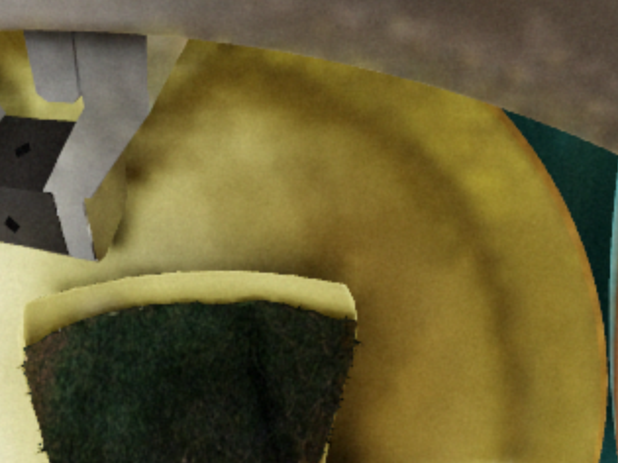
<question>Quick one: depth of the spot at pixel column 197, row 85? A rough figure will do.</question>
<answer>roughly 3 inches</answer>
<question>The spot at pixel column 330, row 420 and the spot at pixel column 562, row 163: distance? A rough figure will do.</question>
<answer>roughly 3 inches</answer>
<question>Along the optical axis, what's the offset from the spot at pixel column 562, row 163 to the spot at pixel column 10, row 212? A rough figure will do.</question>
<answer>roughly -1 inch</answer>
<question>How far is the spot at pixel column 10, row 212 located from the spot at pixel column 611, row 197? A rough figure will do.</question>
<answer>roughly 5 inches</answer>
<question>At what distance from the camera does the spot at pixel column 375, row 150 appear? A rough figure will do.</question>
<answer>roughly 4 inches</answer>
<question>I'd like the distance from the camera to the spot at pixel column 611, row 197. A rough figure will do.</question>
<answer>roughly 4 inches</answer>
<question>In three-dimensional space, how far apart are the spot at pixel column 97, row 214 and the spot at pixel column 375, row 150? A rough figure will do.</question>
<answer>roughly 2 inches</answer>
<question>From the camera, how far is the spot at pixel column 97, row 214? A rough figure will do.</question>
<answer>roughly 3 inches</answer>
